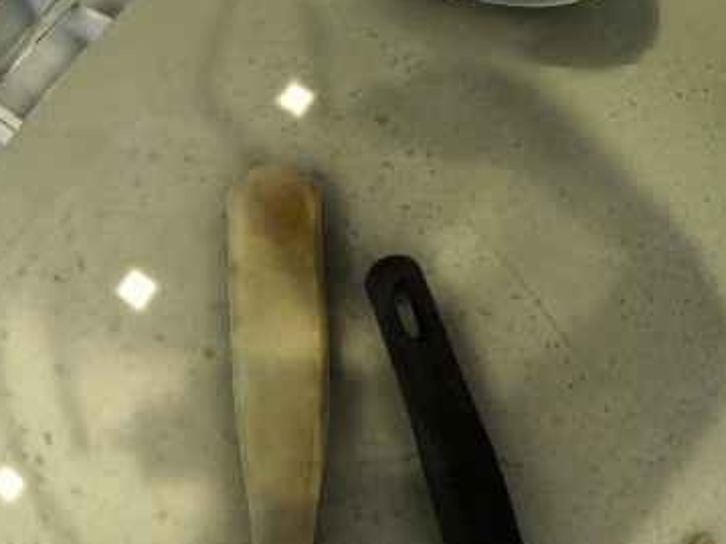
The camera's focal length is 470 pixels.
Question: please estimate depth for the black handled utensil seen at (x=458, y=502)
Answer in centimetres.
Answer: Its depth is about 11.3 cm.

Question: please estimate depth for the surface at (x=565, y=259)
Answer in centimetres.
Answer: Its depth is about 15.2 cm.

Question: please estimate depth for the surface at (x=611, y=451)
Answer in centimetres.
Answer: Its depth is about 14.4 cm.

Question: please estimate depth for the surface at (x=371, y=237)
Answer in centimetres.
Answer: Its depth is about 14.1 cm.

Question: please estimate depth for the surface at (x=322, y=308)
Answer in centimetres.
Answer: Its depth is about 11.9 cm.

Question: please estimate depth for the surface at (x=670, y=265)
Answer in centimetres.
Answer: Its depth is about 16.1 cm.

